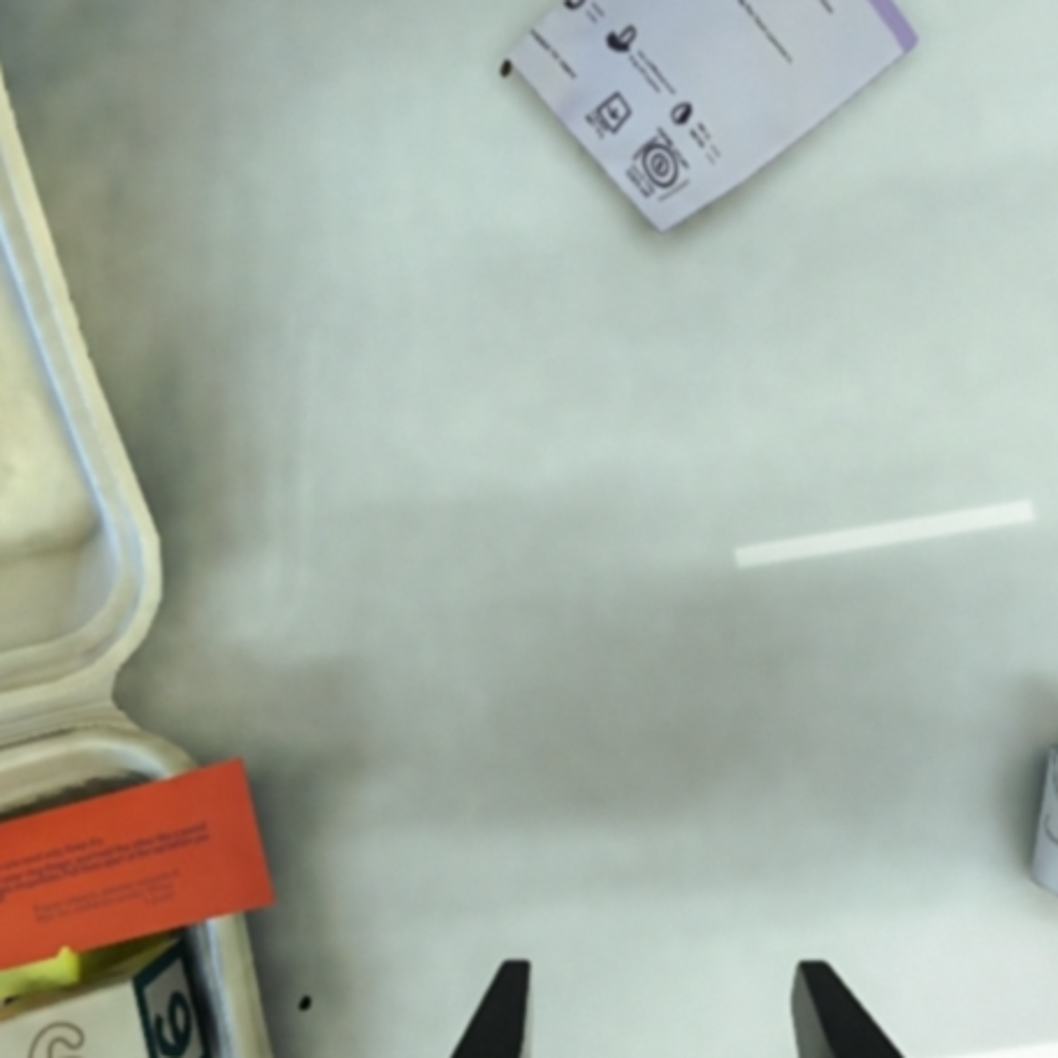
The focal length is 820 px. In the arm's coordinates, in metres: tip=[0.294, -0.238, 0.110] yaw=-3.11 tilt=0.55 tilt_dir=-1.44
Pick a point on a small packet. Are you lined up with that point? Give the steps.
Small packet: pixel (708, 75)
Spot straight below the gripper: (653, 869)
Gap right in the picture ≈ 0.014 m
Gap up in the picture ≈ 0.184 m
Picture right, in the arm's axes = (cos(yaw), sin(yaw)) = (cos(-3.11), sin(-3.11)) = (-1.000, -0.032)
Picture up, in the arm's axes = (-sin(yaw), cos(yaw)) = (0.032, -1.000)
Move = gap right * picture right + gap up * picture up = 0.014 * (-1.000, -0.032) + 0.184 * (0.032, -1.000) = (-0.008, -0.184) m
New position = tip + move = (0.294, -0.238) + (-0.008, -0.184) = (0.286, -0.422) m
Distance to move = sqrt((-0.008)^2 + (-0.184)^2) = 0.184 m
Lined up (within 0.02 m)? 0.184 >= 0.02, so no
